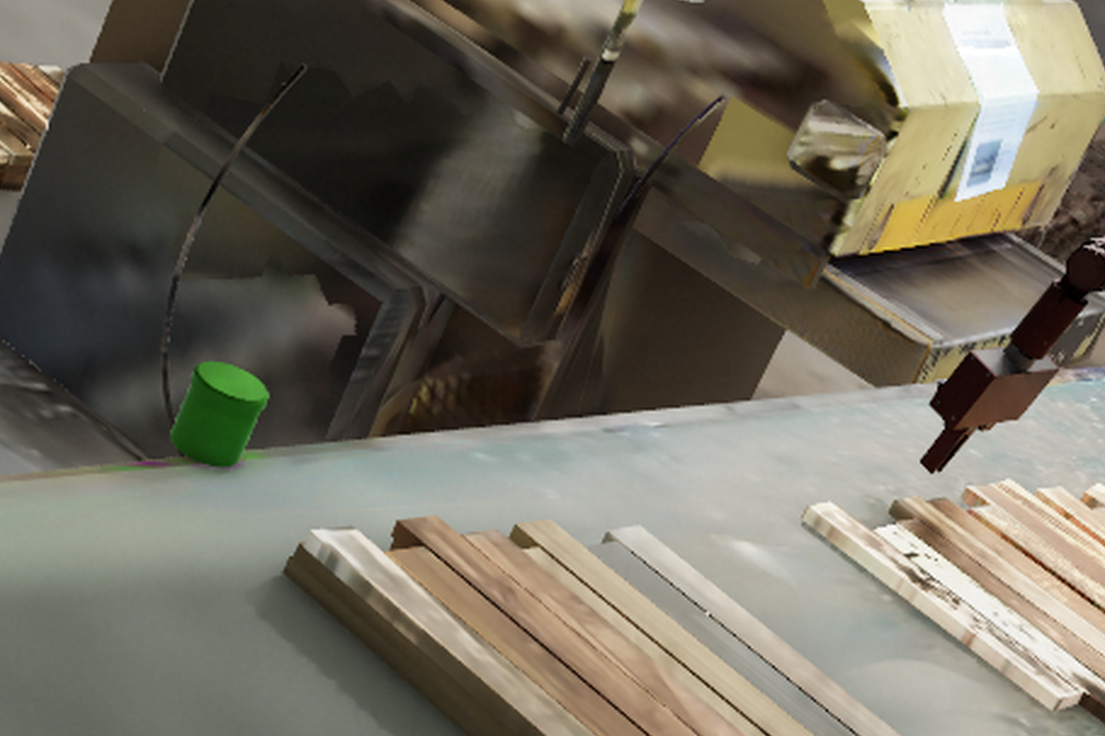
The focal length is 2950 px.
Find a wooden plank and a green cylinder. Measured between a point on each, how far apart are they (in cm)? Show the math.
Wooden plank: at (501, 681), depth: about 252.3 cm
Green cylinder: at (202, 419), depth: about 273.5 cm
Gap in the image plane: about 36.8 cm
Depth gap = 273.5 - 252.3 = 21.2 cm
Total distance = sqrt(gap in the image plane^2 + depth gap^2) = sqrt(36.8^2 + 21.2^2) = 42.5 cm
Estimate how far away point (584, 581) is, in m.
2.808
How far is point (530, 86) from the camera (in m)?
4.232
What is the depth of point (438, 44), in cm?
423.7
